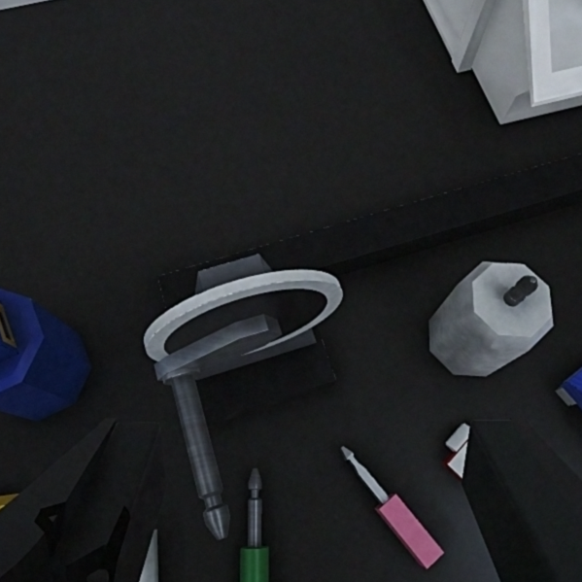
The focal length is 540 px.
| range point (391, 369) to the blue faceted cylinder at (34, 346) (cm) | 19 |
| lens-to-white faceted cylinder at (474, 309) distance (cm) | 26 |
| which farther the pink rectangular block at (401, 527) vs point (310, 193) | point (310, 193) |
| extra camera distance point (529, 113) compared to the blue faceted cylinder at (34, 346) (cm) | 12 |
